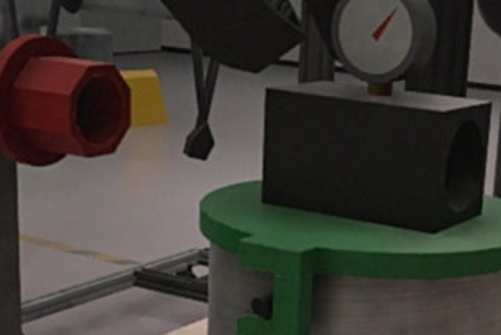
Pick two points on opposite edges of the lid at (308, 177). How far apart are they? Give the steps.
True size ≈ 9.9 cm
Opposite edges: (199, 218), (491, 110)
Size in the image = √((491 − 199)² + (218 − 110)²) = 311 px
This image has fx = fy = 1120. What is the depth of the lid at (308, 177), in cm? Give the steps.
Distance from the camera = focal length × true size ÷ size in the image = 1120 × 9.9 ÷ 311 = 35.7 cm
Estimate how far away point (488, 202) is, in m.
0.399
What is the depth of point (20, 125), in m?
0.415
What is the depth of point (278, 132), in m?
0.362
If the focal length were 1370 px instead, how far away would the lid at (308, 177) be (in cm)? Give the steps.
Distance from the camera = focal length × true size ÷ size in the image = 1370 × 9.9 ÷ 311 = 43.6 cm
